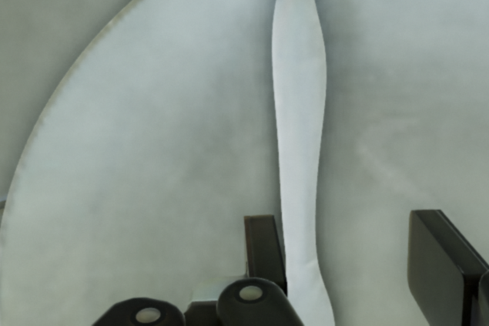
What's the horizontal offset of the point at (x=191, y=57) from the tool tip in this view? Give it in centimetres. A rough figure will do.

4 centimetres left.

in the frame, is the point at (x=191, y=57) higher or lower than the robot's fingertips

Higher.

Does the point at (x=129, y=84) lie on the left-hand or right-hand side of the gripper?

Left.

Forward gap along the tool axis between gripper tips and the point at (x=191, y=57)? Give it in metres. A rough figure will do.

0.02 metres.

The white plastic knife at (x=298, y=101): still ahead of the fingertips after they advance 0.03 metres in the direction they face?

Nope.

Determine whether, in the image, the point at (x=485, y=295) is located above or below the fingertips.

Below.

